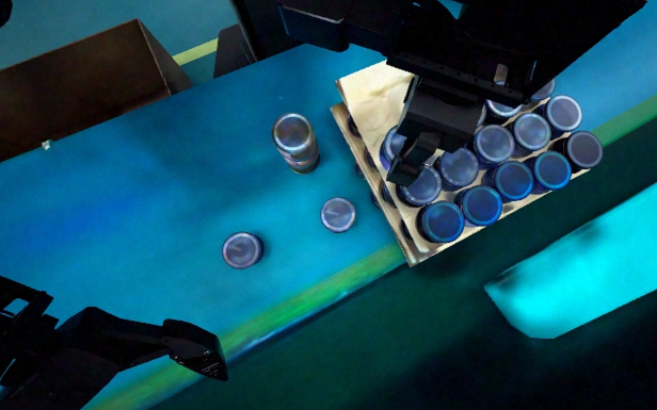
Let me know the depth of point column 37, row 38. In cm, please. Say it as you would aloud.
one hundred thirty-five centimetres

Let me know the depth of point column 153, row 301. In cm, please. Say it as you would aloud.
fifty-three centimetres

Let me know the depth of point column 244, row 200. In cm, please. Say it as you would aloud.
fifty-five centimetres

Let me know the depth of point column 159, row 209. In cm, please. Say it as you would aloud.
fifty-five centimetres

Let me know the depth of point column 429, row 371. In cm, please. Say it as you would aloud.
fifty-one centimetres

